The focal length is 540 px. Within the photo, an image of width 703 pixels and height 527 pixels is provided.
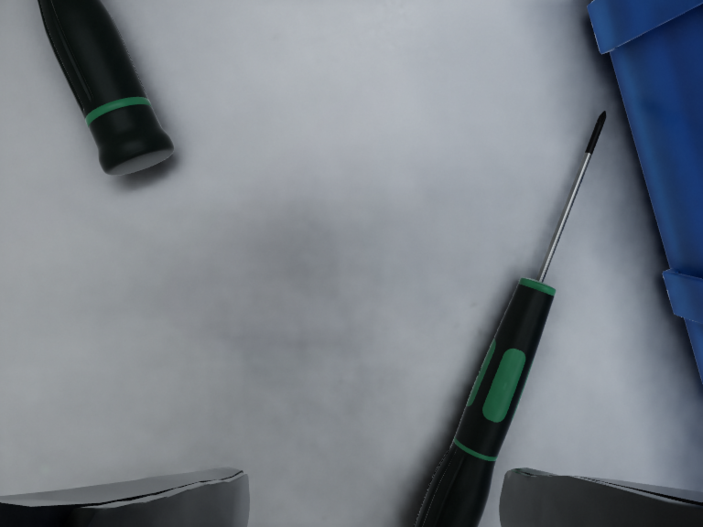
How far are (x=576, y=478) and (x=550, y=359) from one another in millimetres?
92

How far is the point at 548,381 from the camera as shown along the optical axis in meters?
0.159

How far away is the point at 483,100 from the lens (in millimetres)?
148

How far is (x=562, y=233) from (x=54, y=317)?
0.476 ft

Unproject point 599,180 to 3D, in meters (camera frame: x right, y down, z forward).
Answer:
(0.070, -0.023, 0.152)

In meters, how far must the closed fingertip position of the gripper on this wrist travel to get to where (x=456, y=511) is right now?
0.060

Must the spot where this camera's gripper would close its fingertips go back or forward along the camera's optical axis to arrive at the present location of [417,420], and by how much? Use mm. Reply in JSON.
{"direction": "forward", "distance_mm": 58}

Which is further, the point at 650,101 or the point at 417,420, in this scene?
the point at 417,420

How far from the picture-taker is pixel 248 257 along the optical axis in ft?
0.494

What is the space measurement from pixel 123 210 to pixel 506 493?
0.387 ft

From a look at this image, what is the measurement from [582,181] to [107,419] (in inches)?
5.96

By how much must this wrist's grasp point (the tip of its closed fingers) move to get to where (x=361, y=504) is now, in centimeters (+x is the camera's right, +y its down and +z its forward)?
(-0.1, 3.7, 6.1)

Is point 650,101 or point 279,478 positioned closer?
point 650,101

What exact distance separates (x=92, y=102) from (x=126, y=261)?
43mm

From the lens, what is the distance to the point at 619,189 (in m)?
0.153

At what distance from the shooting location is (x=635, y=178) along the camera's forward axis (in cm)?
15.3

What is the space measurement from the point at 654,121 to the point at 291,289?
4.10 inches

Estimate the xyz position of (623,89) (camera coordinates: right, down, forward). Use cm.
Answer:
(7.2, -4.6, 14.3)

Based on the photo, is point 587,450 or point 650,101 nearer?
point 650,101

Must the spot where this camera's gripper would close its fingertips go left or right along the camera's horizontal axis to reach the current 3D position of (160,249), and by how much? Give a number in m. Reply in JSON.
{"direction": "left", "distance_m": 0.056}

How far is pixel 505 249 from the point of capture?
153 millimetres

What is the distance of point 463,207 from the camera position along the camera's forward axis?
15.1 cm

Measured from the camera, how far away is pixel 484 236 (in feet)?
0.501

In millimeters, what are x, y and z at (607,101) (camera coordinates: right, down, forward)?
(71, -45, 149)

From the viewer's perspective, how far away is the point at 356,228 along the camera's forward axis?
0.495 feet
